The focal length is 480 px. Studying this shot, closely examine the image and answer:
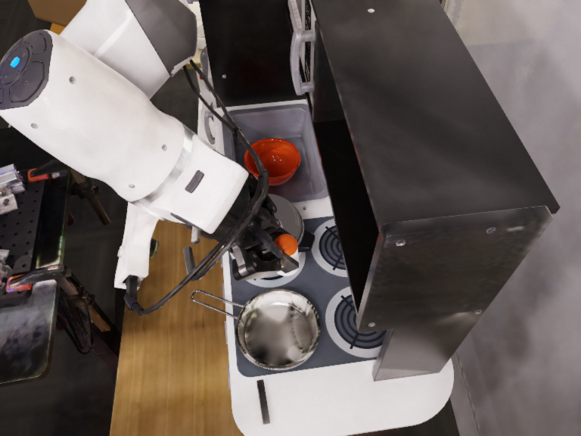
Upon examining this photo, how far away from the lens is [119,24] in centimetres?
41.8

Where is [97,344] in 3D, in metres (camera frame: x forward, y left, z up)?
(1.273, 0.510, -0.332)

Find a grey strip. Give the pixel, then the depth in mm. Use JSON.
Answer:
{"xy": [262, 389], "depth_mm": 664}

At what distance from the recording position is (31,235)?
0.904 m

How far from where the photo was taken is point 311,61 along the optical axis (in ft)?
2.133

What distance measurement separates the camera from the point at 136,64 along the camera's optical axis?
1.422ft

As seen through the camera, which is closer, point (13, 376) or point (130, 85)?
point (130, 85)

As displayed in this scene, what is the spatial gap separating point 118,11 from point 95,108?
112 mm

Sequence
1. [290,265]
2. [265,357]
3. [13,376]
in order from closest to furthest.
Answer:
[290,265], [265,357], [13,376]

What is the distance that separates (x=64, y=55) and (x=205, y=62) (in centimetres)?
75.2

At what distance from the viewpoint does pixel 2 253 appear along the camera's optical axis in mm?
878

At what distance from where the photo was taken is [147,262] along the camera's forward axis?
1.553ft

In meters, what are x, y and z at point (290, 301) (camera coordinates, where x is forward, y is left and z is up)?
(0.734, -0.001, -0.127)

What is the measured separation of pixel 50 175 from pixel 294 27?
23.57 inches

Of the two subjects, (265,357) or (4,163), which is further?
(4,163)

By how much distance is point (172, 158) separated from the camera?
0.411 meters

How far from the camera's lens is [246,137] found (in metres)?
1.035

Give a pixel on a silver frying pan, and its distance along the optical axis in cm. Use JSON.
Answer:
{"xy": [263, 326], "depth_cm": 72.0}

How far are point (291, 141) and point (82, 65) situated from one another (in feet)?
2.325

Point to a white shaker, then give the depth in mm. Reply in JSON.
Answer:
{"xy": [292, 246], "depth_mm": 570}
